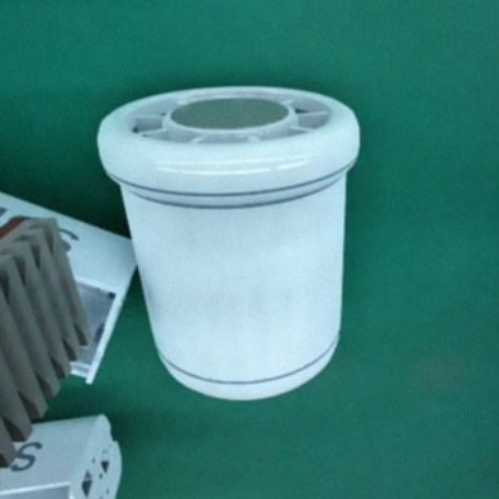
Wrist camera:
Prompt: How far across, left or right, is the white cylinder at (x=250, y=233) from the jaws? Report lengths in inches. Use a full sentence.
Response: Laterally, the white cylinder at (x=250, y=233) lies away from the gripper tips by 0.5 inches to the left.

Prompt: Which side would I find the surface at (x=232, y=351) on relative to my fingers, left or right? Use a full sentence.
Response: To center on the surface at (x=232, y=351), the arm must translate left.

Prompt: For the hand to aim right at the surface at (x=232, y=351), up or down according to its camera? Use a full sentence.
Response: To aim directly at the surface at (x=232, y=351), the end effector must shift, in its own camera frame, down.

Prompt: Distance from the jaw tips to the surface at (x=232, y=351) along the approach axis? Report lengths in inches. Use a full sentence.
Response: The forward offset of the surface at (x=232, y=351) from the gripper's fingertips along the gripper's pointing direction is 1.1 inches.

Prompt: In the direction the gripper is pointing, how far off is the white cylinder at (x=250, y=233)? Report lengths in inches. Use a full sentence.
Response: Depth-wise, along the approach, the white cylinder at (x=250, y=233) lies in front of the fingers by 1.0 inches.

